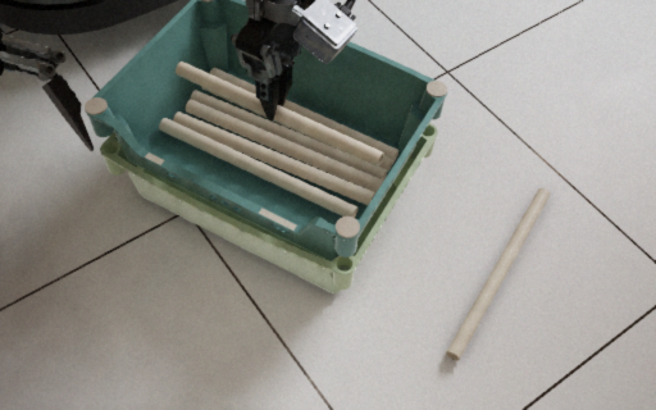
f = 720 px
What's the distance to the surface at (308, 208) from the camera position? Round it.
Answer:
Approximately 0.78 m
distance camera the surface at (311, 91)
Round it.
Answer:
Approximately 0.86 m
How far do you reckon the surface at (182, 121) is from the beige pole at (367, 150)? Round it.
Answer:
Approximately 0.23 m
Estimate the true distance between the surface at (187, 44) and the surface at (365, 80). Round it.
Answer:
Approximately 0.21 m
